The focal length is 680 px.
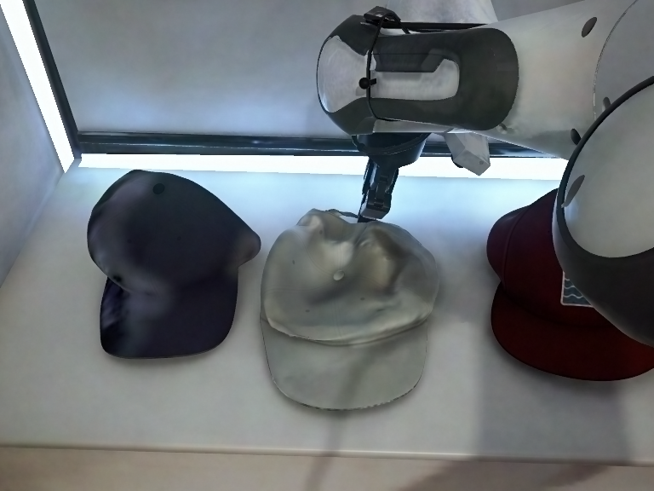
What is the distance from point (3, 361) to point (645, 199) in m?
0.688

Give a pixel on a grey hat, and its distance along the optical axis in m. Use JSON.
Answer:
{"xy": [364, 310], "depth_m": 0.719}

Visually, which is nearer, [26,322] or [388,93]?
[388,93]

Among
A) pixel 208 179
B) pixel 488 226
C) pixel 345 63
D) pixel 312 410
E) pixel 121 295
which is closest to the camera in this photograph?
pixel 345 63

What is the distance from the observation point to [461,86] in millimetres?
420

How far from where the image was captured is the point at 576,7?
0.388 m

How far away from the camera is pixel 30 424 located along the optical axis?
0.661 meters

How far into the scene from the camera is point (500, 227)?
79.0 centimetres

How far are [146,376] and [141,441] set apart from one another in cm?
7.8

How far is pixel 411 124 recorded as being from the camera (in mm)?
582

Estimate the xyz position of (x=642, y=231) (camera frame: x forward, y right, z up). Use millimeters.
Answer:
(213, 99, 4)

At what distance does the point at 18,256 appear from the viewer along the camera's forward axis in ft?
2.775

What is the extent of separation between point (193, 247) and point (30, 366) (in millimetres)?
211

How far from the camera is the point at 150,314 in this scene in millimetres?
730

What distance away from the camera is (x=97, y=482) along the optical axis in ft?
2.366

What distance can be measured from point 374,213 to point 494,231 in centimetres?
14.5

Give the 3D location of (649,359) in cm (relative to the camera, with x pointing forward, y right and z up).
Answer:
(66.8, 31.9, -11.2)

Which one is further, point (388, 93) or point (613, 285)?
point (388, 93)
